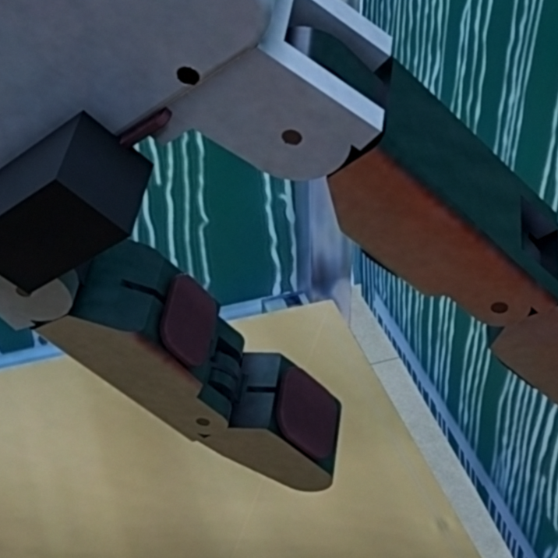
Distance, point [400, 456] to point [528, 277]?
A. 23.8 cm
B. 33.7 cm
B

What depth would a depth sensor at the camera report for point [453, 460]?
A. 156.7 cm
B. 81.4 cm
A

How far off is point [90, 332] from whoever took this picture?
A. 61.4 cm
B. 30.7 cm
B

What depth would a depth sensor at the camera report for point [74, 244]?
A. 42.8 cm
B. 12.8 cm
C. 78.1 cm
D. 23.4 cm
D

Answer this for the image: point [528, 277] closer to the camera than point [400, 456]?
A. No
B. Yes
B

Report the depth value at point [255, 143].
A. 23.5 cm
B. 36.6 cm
A

